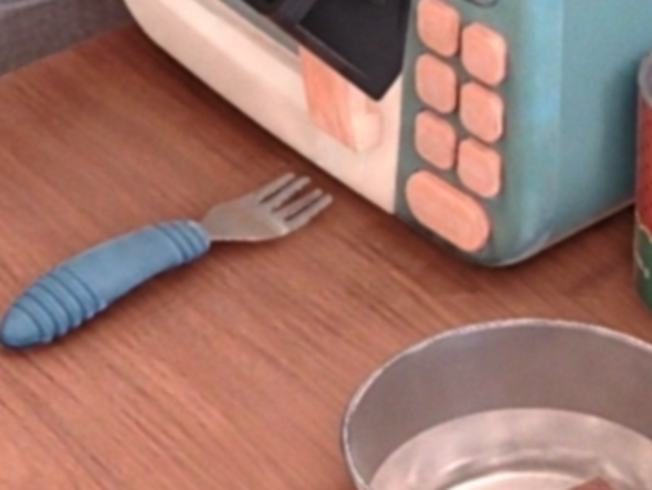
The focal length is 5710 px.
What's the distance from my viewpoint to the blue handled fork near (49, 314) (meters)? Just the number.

1.87

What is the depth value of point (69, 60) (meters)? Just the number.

2.01

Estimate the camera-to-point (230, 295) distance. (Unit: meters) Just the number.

1.89

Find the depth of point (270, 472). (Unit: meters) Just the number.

1.82

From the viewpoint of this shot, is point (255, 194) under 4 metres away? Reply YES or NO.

YES.

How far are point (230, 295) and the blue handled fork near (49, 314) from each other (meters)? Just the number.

0.07

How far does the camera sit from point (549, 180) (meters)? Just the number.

1.86

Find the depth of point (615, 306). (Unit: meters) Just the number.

1.89

